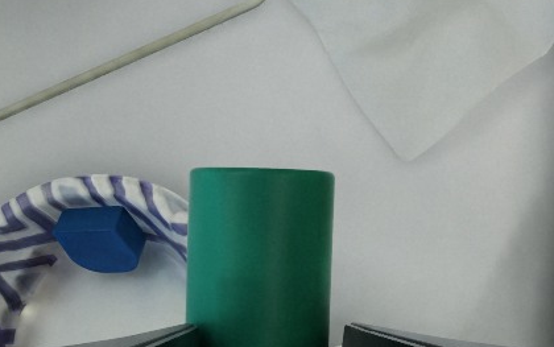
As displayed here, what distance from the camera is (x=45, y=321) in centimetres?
23.5

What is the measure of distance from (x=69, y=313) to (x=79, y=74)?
0.389ft

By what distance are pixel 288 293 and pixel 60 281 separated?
7.54 inches

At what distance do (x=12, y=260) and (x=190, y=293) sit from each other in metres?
0.17

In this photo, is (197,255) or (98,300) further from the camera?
(98,300)

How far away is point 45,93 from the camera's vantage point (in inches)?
9.48

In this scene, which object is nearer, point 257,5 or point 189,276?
point 189,276

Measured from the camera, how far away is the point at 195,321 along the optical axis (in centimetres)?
8.9

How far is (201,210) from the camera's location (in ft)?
0.29

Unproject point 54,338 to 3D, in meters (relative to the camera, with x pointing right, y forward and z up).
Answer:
(-0.110, 0.232, -0.081)

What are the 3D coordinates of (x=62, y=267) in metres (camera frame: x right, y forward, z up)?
(-0.107, 0.237, -0.047)

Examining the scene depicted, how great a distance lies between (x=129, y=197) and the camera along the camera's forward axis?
205 millimetres

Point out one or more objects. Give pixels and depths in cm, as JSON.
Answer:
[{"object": "blue block", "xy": [99, 235], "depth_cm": 20.5}, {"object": "green cylinder", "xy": [259, 333], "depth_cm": 8.4}]

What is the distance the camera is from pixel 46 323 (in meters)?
0.23

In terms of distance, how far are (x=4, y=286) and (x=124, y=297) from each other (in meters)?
0.06

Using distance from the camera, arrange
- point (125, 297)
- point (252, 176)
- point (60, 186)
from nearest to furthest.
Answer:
point (252, 176) → point (60, 186) → point (125, 297)

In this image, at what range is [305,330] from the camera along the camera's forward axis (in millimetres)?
87

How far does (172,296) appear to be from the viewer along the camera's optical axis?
0.23 meters
